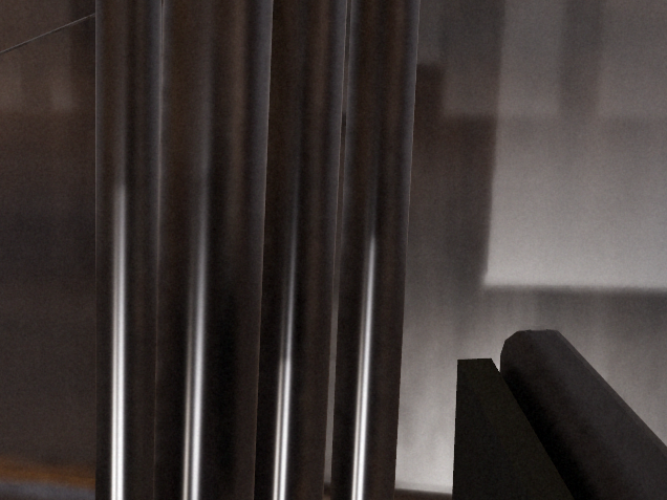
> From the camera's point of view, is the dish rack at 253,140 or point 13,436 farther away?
point 13,436
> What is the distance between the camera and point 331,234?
110 mm
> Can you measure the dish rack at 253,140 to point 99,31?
62 mm
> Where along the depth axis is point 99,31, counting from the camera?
138 mm
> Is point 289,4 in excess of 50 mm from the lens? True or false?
true
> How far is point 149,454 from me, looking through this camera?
145 mm
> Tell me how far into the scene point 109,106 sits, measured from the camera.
138 mm
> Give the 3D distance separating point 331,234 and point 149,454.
48 mm
